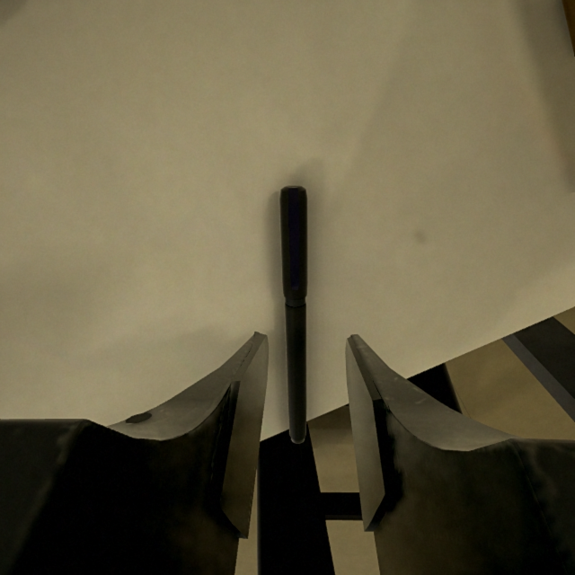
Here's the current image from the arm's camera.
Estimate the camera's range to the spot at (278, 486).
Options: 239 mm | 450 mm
450 mm
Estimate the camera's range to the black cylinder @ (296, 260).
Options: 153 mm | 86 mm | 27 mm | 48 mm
153 mm
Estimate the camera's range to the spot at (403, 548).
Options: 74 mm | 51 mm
74 mm
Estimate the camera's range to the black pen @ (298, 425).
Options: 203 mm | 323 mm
203 mm
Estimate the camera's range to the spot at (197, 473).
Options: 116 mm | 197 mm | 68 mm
68 mm
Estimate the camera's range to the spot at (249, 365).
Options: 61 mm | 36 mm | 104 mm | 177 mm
104 mm
